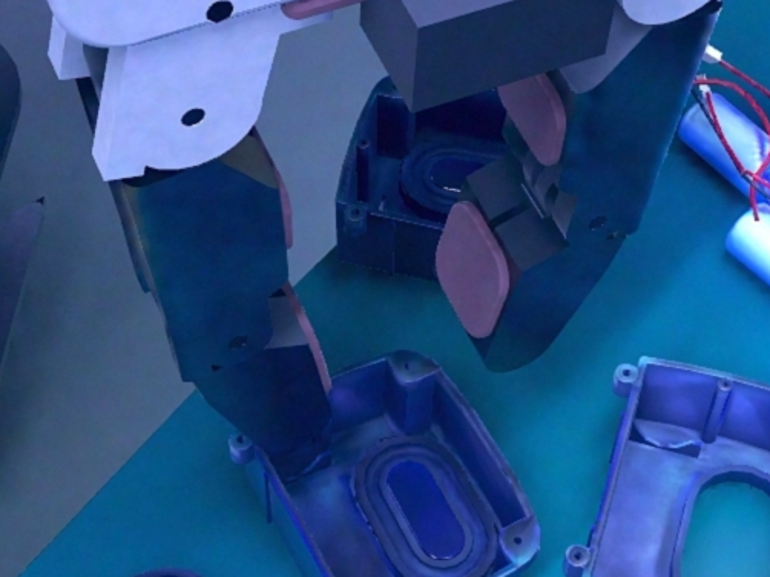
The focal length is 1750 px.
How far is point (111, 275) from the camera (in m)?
1.463
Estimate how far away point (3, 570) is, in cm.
130.7
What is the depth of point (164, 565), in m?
0.488
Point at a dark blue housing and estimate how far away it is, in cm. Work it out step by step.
Location: (312, 494)
Opposite edges: (294, 562), (500, 451)
Apparent size = √((500 - 294)² + (562 - 451)²) = 234 px
Actual size ≈ 6.3 cm
Distance = focal length · actual size / apparent size = 1750 · 6.3 / 234 = 47.1 cm
